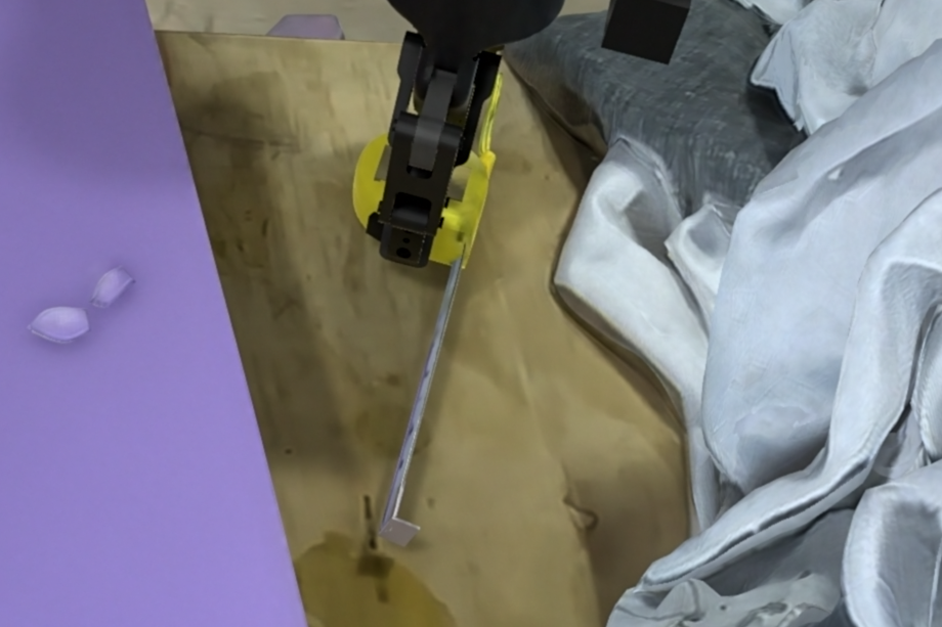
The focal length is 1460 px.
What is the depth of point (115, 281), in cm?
43.4
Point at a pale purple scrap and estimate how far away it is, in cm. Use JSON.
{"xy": [53, 326], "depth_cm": 42.0}
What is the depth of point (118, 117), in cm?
47.9
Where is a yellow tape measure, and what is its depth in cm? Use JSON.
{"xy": [462, 188], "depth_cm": 64.4}
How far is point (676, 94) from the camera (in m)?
0.676
